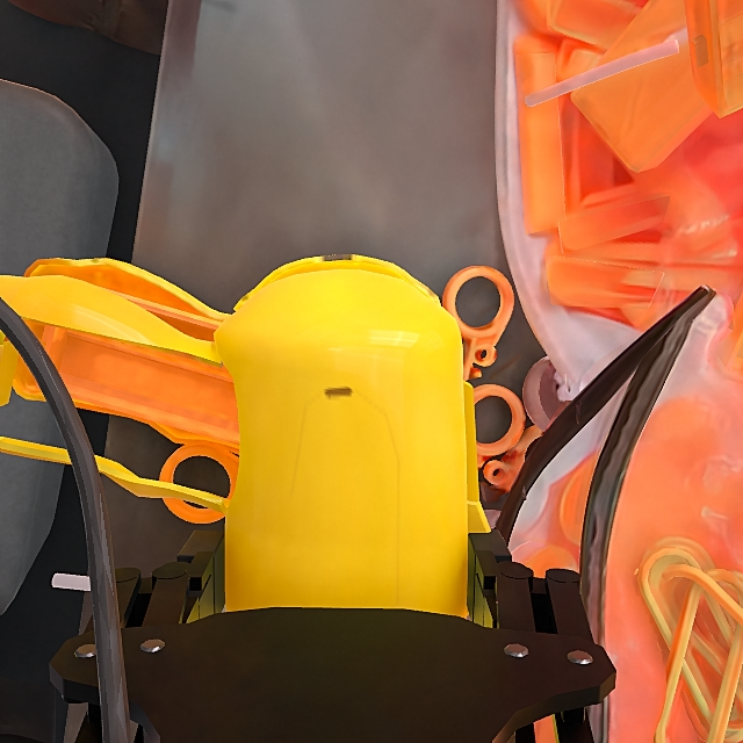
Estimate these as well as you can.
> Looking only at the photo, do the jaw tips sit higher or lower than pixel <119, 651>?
higher
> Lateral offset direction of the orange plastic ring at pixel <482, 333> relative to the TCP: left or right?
right
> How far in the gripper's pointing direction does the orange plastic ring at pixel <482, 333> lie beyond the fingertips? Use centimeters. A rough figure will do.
7 cm
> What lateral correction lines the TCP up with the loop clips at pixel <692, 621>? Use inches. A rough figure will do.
right by 4 in
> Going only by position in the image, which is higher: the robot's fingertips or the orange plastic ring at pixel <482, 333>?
the orange plastic ring at pixel <482, 333>
